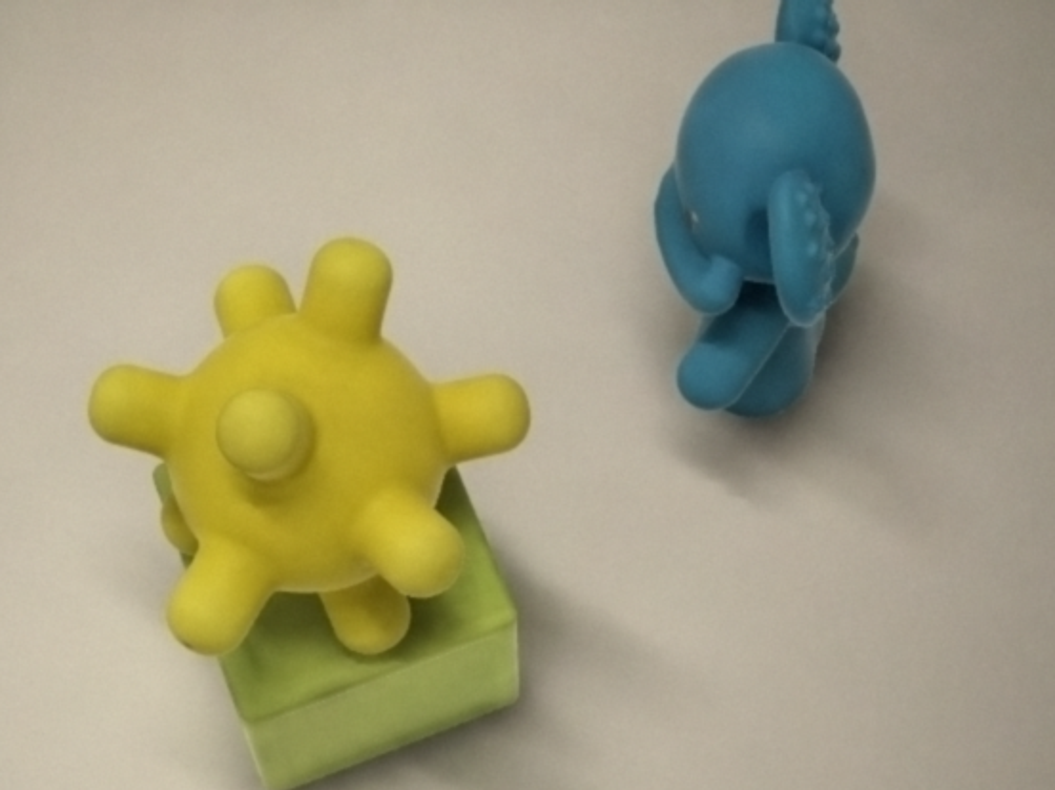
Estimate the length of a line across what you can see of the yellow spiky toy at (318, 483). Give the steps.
Physical size: about 5.7 cm
Edge pixels: (198, 366), (433, 595)
Size in pixels = sqrt((433 - 198)^2 + (595 - 366)^2) = 328 px
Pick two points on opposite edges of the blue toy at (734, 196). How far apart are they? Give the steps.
Physical size: about 3.9 cm
Edge pixels: (662, 178), (858, 228)
Size in pixels = sqrt((858 - 662)^2 + (228 - 178)^2) = 202 px
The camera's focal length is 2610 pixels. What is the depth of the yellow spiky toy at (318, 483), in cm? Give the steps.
Depth = focal length * physical size / size in pixels = 2610 * 5.7 / 328 = 45.4 cm
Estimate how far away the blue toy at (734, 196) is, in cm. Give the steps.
Depth = focal length * physical size / size in pixels = 2610 * 3.9 / 202 = 50.4 cm
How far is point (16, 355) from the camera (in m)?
0.566
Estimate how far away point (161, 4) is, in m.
0.597
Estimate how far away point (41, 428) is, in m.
0.559
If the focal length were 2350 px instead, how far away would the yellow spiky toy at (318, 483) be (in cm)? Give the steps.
Depth = focal length * physical size / size in pixels = 2350 * 5.7 / 328 = 40.8 cm
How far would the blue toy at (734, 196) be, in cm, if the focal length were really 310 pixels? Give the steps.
Depth = focal length * physical size / size in pixels = 310 * 3.9 / 202 = 6.0 cm
